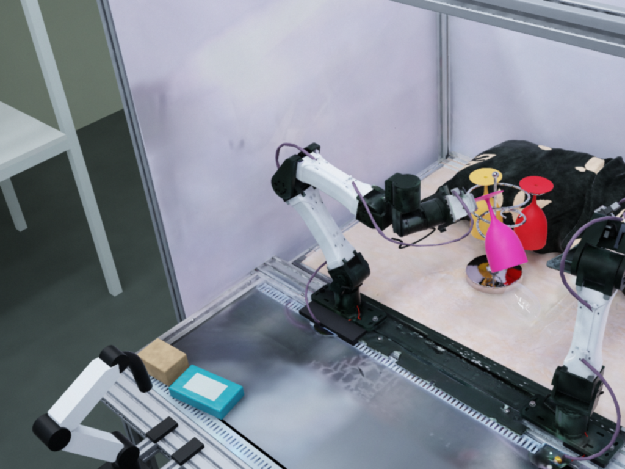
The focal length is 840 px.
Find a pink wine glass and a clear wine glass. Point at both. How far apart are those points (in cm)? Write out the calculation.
Pink wine glass: at (503, 255), depth: about 180.5 cm
Clear wine glass: at (518, 298), depth: about 194.7 cm
Difference across the image: about 12.4 cm
Depth difference = 194.7 - 180.5 = 14.2 cm
Distance = sqrt(difference across the image^2 + depth difference^2) = sqrt(12.4^2 + 14.2^2) = 18.9 cm
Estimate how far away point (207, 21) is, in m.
1.83
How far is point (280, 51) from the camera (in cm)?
202.5
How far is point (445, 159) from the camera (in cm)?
267.3
